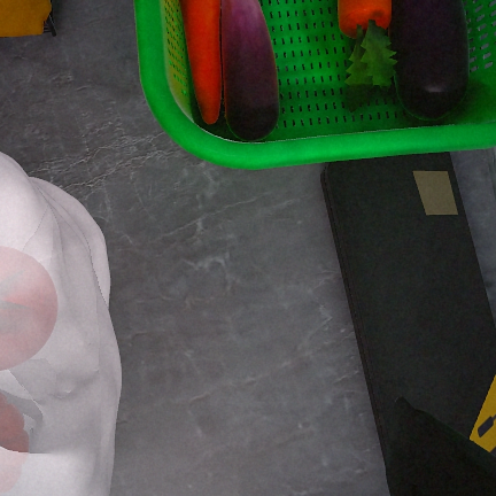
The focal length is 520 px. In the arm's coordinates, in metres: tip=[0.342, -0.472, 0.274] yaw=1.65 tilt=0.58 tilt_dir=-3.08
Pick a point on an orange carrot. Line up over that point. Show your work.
Orange carrot: at (196, 41)
Spot straight below the gripper: (170, 349)
Offset right in the image ≈ 0.018 m
Offset up in the image ≈ 0.222 m
Image right, in the arm's axes = (cos(yaw), sin(yaw)) = (cos(1.65), sin(1.65)) = (-0.079, 0.997)
Image up, in the arm's axes = (-sin(yaw), cos(yaw)) = (-0.997, -0.079)
Move = offset right × image right + offset up × image up = 0.018 × (-0.079, 0.997) + 0.222 × (-0.997, -0.079) = (-0.223, 0.000) m
New position = tip + move = (0.342, -0.472) + (-0.223, 0.000) = (0.119, -0.472) m
Distance to move = √((-0.223)² + 0.000²) = 0.223 m
Lined up already (within 0.02 m)? 0.223 ≥ 0.02, so no
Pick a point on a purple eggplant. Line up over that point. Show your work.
Purple eggplant: at (239, 61)
Spot straight below the gripper: (170, 349)
Offset right in the image ≈ 0.047 m
Offset up in the image ≈ 0.202 m
Image right, in the arm's axes = (cos(yaw), sin(yaw)) = (cos(1.65), sin(1.65)) = (-0.079, 0.997)
Image up, in the arm's axes = (-sin(yaw), cos(yaw)) = (-0.997, -0.079)
Move = offset right × image right + offset up × image up = 0.047 × (-0.079, 0.997) + 0.202 × (-0.997, -0.079) = (-0.205, 0.031) m
New position = tip + move = (0.342, -0.472) + (-0.205, 0.031) = (0.137, -0.441) m
Distance to move = √((-0.205)² + 0.031²) = 0.207 m
Lined up already (within 0.02 m)? 0.207 ≥ 0.02, so no
